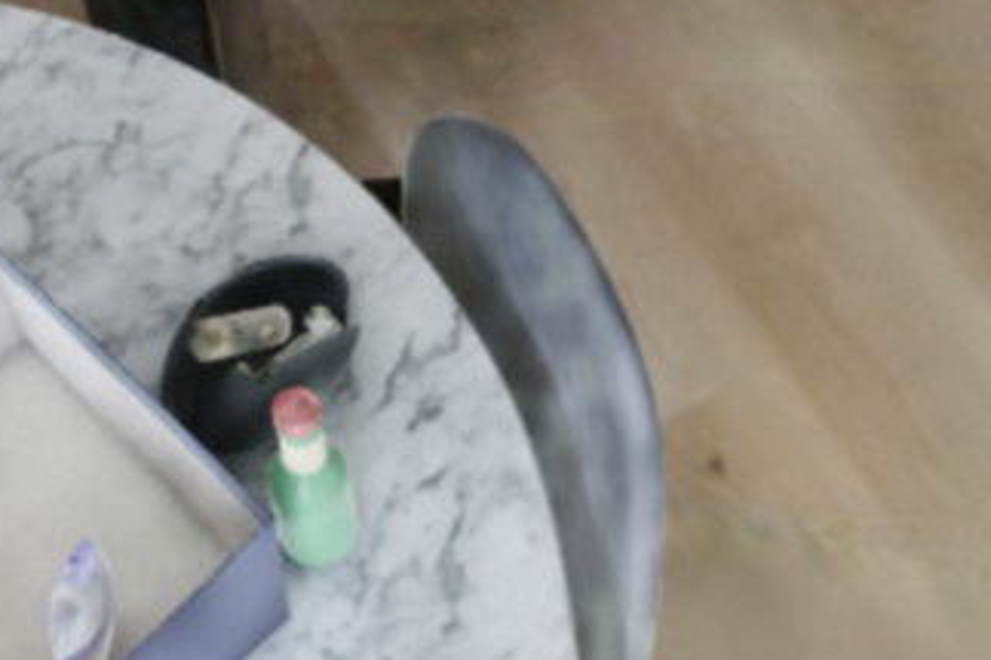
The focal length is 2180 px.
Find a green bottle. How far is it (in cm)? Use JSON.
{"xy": [314, 471], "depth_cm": 122.9}
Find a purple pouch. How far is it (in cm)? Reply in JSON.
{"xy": [93, 584], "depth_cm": 118.9}
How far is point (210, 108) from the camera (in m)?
1.499
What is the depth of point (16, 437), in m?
1.363
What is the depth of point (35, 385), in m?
1.382
